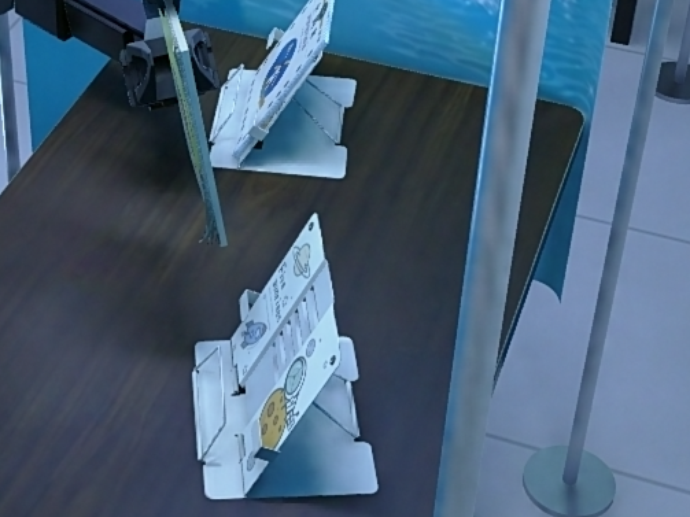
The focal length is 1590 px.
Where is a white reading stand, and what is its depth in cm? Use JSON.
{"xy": [284, 417], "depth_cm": 145.0}
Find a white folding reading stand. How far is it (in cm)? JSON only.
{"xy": [312, 141], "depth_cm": 192.4}
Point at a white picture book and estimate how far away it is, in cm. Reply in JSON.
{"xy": [284, 65], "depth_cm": 189.0}
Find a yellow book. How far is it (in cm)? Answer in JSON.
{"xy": [207, 194], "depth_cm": 150.4}
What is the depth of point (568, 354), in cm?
267.7
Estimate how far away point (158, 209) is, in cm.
182.1
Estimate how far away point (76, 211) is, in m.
1.816
